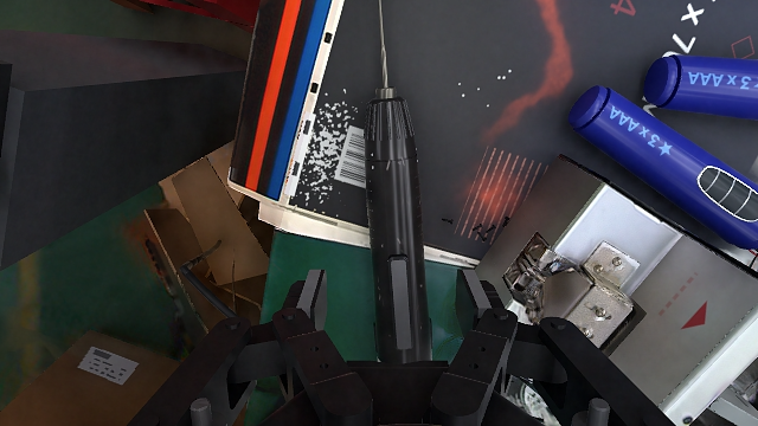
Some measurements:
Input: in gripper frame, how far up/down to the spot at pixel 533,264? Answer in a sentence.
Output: For the arm to point straight at the spot at pixel 533,264, its up/down shift in the end effector's frame is 1.9 cm down.
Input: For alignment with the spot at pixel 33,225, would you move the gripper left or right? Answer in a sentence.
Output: Measured against the claw, the spot at pixel 33,225 lies left.
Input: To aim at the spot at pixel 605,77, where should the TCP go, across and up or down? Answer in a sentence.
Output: Relative to where the gripper currently aims, the spot at pixel 605,77 lies 14.2 cm to the right and 8.5 cm up.
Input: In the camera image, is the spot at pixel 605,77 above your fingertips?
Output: Yes.
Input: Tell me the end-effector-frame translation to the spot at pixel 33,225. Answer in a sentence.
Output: The TCP reaches the spot at pixel 33,225 after a tool-frame translation of 28.1 cm to the left, 3.1 cm down and 17.2 cm forward.
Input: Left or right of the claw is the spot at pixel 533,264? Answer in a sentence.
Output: In the photo, the spot at pixel 533,264 is found to the right of the gripper.
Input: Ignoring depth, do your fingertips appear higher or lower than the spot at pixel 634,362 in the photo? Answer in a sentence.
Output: The fingertips are higher in the photo.
